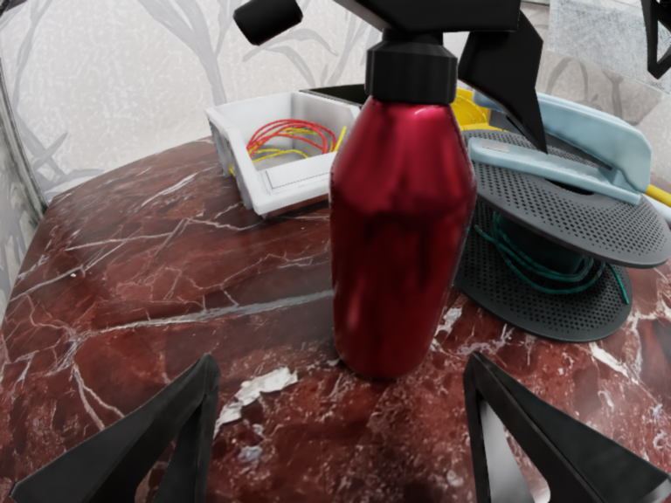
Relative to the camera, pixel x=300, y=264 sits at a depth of 21.0 cm.
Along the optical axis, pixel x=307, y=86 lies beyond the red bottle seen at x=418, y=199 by 49.9 cm.
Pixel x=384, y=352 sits 12.1 cm from the camera.
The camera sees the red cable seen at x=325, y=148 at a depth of 27.3 cm.
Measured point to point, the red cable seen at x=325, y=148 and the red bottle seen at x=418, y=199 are 21.4 cm apart.
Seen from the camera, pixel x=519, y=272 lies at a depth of 18.7 cm.
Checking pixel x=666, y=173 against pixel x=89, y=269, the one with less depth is pixel x=89, y=269.
